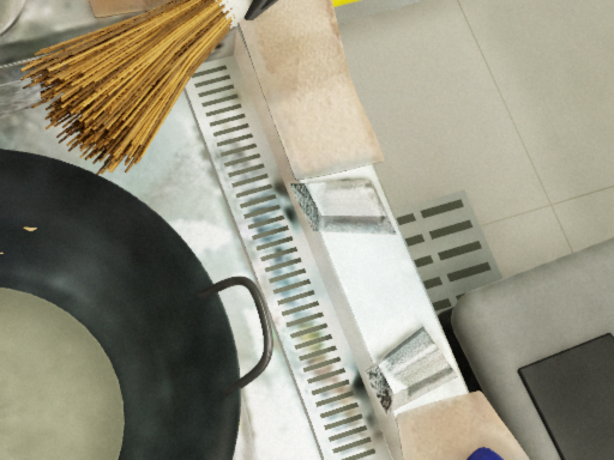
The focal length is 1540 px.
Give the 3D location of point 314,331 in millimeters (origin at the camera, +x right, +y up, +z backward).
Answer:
(8, -101, -1545)

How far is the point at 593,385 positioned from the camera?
2118 millimetres

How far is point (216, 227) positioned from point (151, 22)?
34.3 cm

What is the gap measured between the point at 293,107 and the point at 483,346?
2.242 feet

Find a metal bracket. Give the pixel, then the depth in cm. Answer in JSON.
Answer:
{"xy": [402, 373], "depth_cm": 145.2}

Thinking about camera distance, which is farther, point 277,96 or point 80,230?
point 277,96

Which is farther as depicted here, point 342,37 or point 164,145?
point 342,37

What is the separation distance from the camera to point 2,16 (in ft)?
5.02

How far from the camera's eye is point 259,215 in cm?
159.0

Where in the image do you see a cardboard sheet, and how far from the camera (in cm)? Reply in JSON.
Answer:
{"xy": [458, 416], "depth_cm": 146.5}

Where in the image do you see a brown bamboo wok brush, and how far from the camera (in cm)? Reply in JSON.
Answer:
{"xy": [133, 79], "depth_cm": 125.9}

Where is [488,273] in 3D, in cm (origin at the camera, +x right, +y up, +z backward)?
(28.3, -6.8, -240.4)

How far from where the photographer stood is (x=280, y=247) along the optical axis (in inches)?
62.12

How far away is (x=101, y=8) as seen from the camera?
1601 millimetres

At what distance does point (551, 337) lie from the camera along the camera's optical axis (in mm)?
2148

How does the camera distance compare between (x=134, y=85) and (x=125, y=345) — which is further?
(x=125, y=345)

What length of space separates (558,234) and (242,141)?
0.95 meters

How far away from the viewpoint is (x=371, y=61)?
2.54 meters

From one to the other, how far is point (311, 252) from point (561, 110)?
106.8 centimetres

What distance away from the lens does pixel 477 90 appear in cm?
253.7
